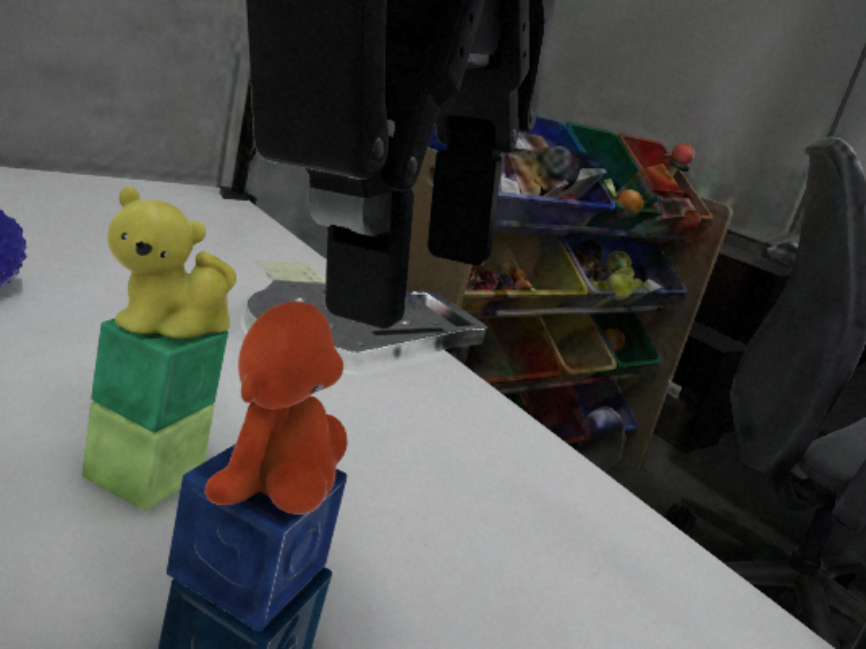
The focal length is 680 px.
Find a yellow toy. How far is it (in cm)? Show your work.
Position in the image: (154, 250)
Endpoints: (160, 334), (178, 208)
Size in pixels = √((178 - 160)² + (334 - 208)²) = 127 px
Actual size ≈ 7.6 cm
Distance = focal length · actual size / size in pixels = 680 · 7.6 / 127 = 40.7 cm
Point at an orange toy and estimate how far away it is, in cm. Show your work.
Position in the image: (280, 447)
Endpoints: (268, 496), (316, 307)
Size in pixels = √((316 - 268)² + (496 - 307)²) = 195 px
Actual size ≈ 7.9 cm
Distance = focal length · actual size / size in pixels = 680 · 7.9 / 195 = 27.5 cm
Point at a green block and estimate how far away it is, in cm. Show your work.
Position in the image: (154, 402)
Endpoints: (150, 431), (163, 335)
Size in pixels = √((163 - 150)² + (431 - 335)²) = 97 px
Actual size ≈ 5.7 cm
Distance = focal length · actual size / size in pixels = 680 · 5.7 / 97 = 40.0 cm
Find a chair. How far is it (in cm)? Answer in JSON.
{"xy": [811, 303], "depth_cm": 133.6}
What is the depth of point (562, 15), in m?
1.758
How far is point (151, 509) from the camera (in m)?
0.422
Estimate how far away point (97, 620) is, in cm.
33.9
